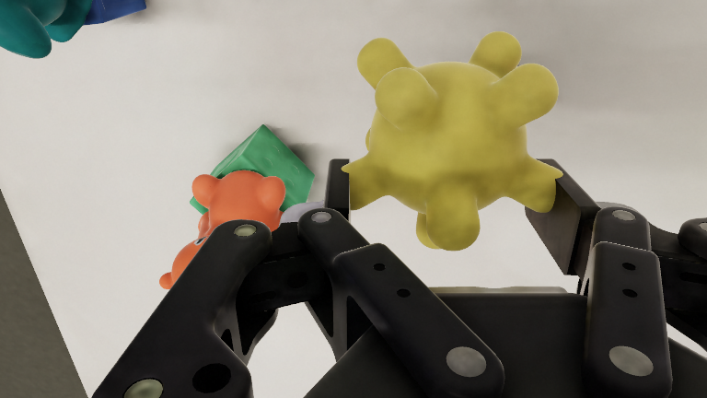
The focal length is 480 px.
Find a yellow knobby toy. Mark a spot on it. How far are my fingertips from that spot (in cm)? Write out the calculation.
Where the fingertips would meet: at (437, 176), depth ≈ 17.1 cm
Yellow knobby toy: at (453, 122), depth ≈ 13.3 cm
Ahead = object depth − fingertip depth = 13.3 − 17.1 = -3.8 cm
Right of the fingertips ≈ -0.2 cm
Down from the fingertips ≈ -1.3 cm
Distance = √(ahead² + right² + down²) = √((-3.8)² + (-0.2)² + (-1.3)²) = 4.0 cm
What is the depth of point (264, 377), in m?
0.47
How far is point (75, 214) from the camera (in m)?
0.40
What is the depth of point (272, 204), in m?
0.29
